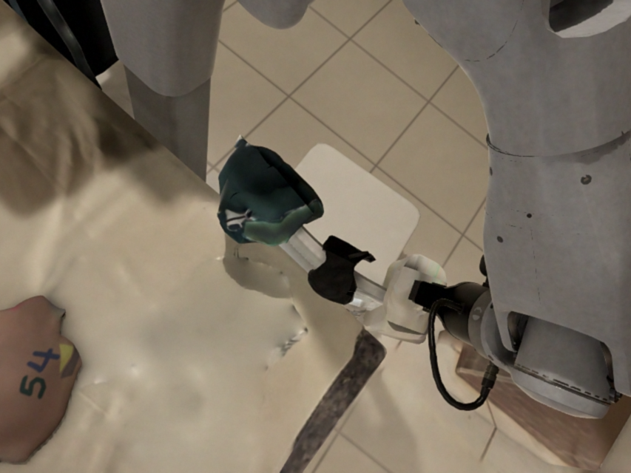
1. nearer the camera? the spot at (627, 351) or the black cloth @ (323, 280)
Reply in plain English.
Comparing the spot at (627, 351) with the black cloth @ (323, 280), the nearer to the camera is the spot at (627, 351).
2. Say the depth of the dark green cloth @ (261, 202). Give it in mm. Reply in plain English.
The depth of the dark green cloth @ (261, 202) is 673 mm.
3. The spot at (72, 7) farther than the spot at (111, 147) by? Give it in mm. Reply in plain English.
The spot at (72, 7) is farther from the camera than the spot at (111, 147) by 470 mm.
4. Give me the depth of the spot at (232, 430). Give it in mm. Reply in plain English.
Measured from the camera, the spot at (232, 430) is 738 mm away.
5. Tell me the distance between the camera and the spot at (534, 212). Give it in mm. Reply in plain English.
The spot at (534, 212) has a depth from the camera of 281 mm.
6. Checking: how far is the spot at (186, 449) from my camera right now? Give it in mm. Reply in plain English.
The depth of the spot at (186, 449) is 715 mm.
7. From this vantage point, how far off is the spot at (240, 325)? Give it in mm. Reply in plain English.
Seen from the camera, the spot at (240, 325) lies at a depth of 796 mm.
